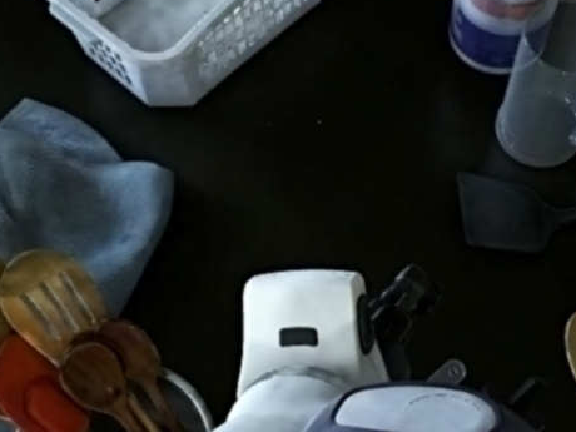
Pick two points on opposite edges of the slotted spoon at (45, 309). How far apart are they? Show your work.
Actual span ≈ 6.2 cm
Opposite edges: (21, 334), (85, 270)
Span in the image = sqrt((85 - 21)^2 + (334 - 270)^2) = 91 px
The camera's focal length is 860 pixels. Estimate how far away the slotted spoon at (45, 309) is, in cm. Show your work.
Distance from the camera = focal length * actual span / span in the image = 860 * 6.2 / 91 = 58.6 cm
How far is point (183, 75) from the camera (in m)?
0.862
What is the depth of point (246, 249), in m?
0.860
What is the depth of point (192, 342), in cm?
82.0
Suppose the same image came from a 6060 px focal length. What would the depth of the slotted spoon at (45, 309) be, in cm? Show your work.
Distance from the camera = focal length * actual span / span in the image = 6060 * 6.2 / 91 = 412.9 cm
